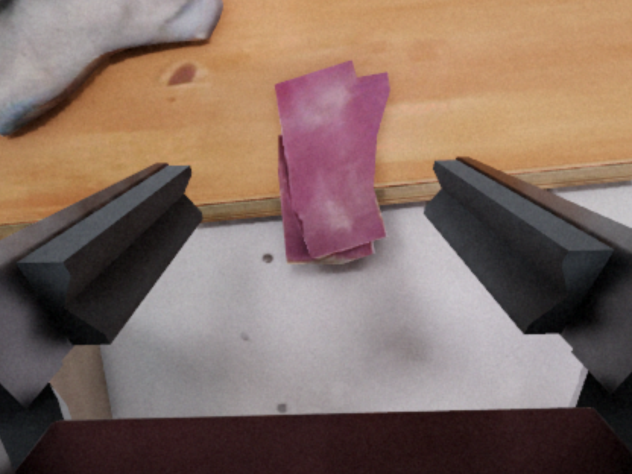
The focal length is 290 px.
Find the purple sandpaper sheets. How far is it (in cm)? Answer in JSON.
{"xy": [338, 154], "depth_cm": 16.1}
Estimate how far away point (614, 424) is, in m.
0.045
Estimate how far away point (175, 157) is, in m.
0.163
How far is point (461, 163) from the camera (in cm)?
9.4
